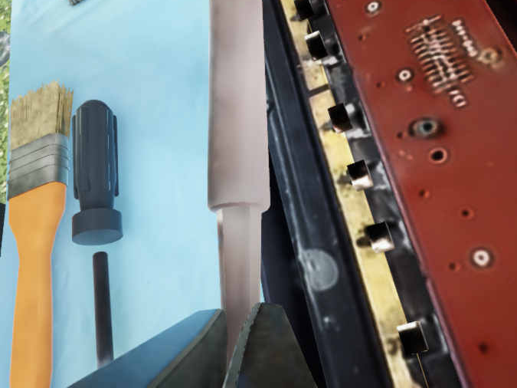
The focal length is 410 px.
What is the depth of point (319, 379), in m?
0.141
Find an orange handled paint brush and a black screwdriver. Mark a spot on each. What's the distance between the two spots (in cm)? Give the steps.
Orange handled paint brush: pixel (32, 219), depth ≈ 20.1 cm
Black screwdriver: pixel (103, 151), depth ≈ 19.5 cm
Offset across the image ≈ 5.1 cm
Depth offset = 20.1 − 19.5 = 0.6 cm
Total distance = √(offset across the image² + depth offset²) = √(5.1² + 0.6²) = 5.1 cm
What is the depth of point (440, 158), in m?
0.130
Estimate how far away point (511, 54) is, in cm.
13.4
